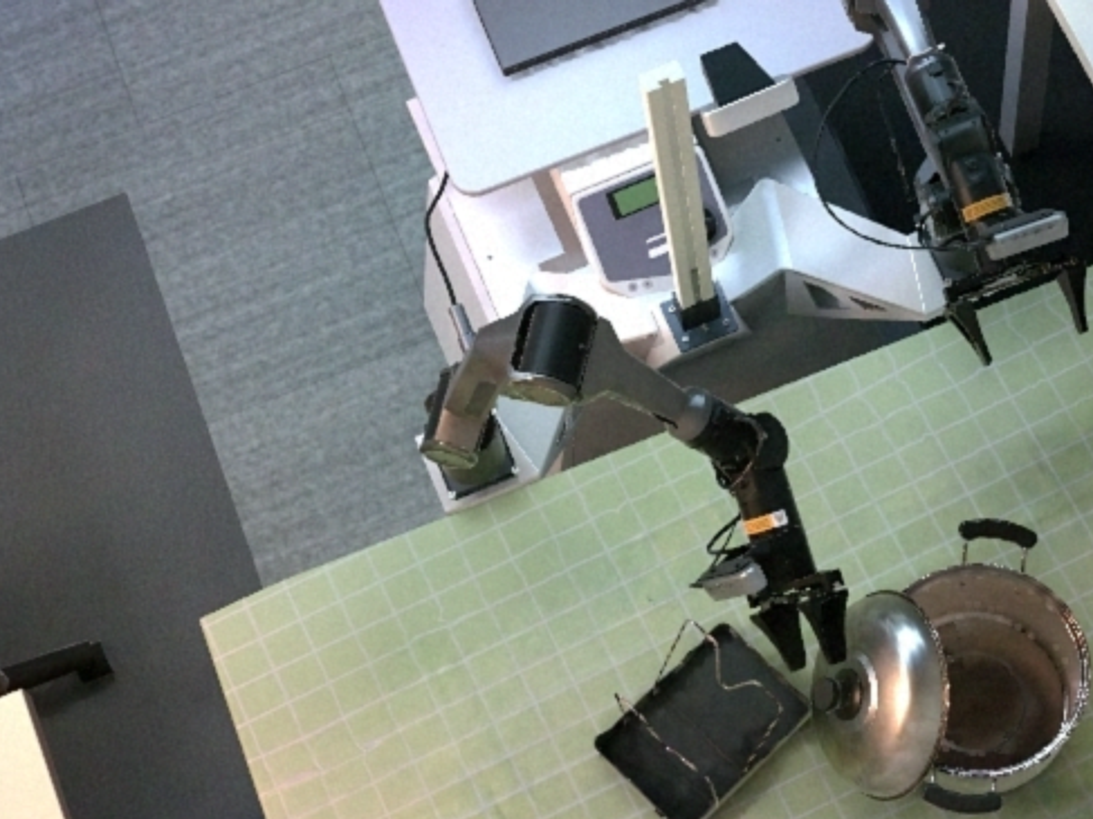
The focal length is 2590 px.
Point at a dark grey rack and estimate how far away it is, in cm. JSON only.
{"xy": [723, 692], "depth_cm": 276.3}
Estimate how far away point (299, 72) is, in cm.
392.4
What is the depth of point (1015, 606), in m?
2.734
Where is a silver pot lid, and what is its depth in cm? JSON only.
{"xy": [885, 721], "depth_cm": 259.0}
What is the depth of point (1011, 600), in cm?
272.1
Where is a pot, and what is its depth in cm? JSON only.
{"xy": [1002, 687], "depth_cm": 274.6}
